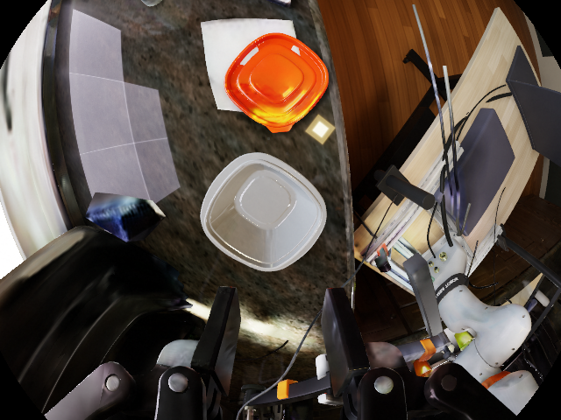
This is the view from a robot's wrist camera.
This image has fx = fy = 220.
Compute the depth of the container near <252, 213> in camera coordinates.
It's 15.6in away.
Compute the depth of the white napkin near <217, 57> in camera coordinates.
It's 11.6in away.
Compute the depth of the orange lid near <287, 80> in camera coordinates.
It's 12.0in away.
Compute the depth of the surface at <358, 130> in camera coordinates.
It's 47.3in away.
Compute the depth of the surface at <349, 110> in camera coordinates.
It's 45.6in away.
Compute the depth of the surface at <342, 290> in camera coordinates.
It's 3.0in away.
